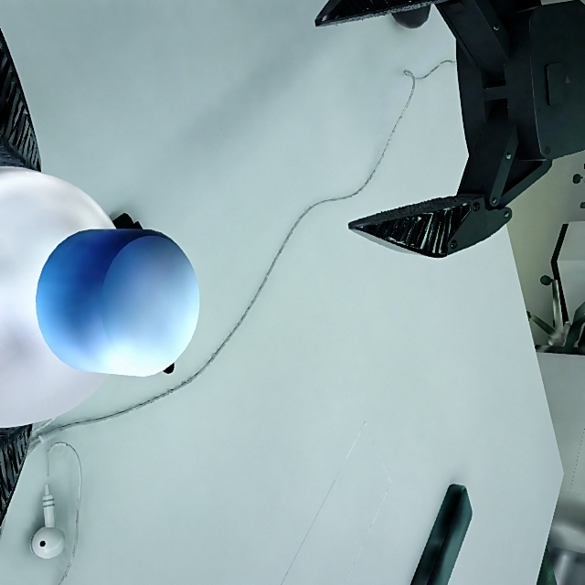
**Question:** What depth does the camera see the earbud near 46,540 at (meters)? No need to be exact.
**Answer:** 0.32 m, roughly.

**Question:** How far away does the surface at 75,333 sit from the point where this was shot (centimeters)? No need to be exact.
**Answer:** I'd estimate 14 cm.

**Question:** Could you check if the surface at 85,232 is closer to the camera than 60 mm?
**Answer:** No.

